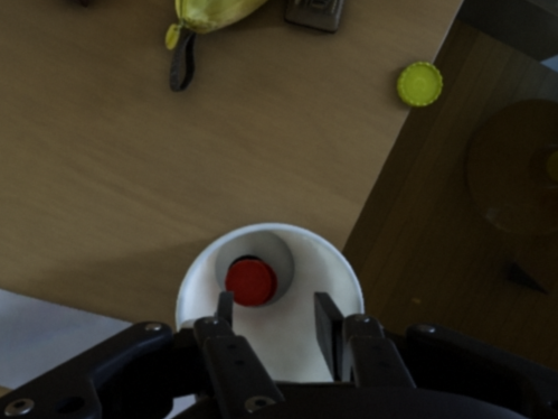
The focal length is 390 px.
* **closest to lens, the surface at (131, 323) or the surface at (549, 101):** The surface at (131, 323).
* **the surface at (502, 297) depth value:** 113.7 centimetres.
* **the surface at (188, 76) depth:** 26.2 centimetres.
